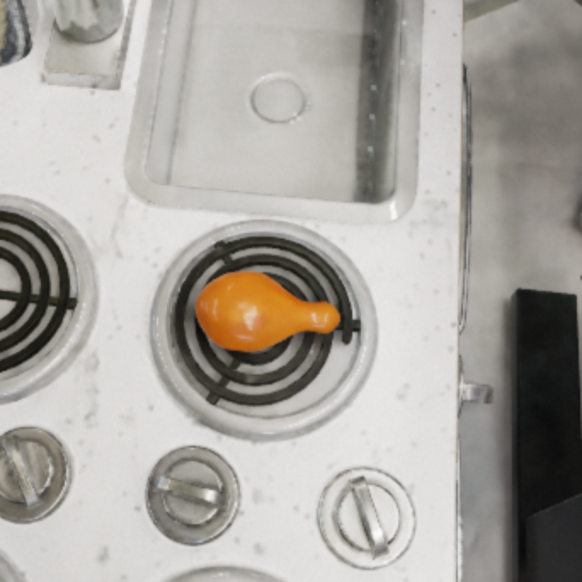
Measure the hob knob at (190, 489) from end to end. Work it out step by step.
Physical span ≈ 3.4 cm
Opposite edges: (178, 464), (207, 522)
Span in pixels = √((207 - 178)² + (522 - 464)²) = 65 px
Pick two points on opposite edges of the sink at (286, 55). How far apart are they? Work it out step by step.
Physical span ≈ 18.6 cm
Opposite edges: (144, 43), (421, 68)
Span in pixels = √((421 - 144)² + (68 - 43)²) = 278 px
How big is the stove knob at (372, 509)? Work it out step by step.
Physical span ≈ 3.5 cm
Opposite edges: (352, 546), (385, 488)
Span in pixels = √((385 - 352)² + (546 - 488)²) = 67 px
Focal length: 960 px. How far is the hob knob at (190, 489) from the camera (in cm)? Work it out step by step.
Depth = focal length · physical span / span in pixels = 960 · 3.4 / 65 = 50.2 cm
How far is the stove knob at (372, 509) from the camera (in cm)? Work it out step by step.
Depth = focal length · physical span / span in pixels = 960 · 3.5 / 67 = 50.1 cm
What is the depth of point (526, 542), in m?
0.992
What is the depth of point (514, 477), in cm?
103.4
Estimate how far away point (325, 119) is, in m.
0.698
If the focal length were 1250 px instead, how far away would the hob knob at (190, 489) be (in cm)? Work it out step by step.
Depth = focal length · physical span / span in pixels = 1250 · 3.4 / 65 = 65.4 cm
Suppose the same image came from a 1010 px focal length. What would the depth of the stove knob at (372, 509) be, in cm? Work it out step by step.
Depth = focal length · physical span / span in pixels = 1010 · 3.5 / 67 = 52.8 cm
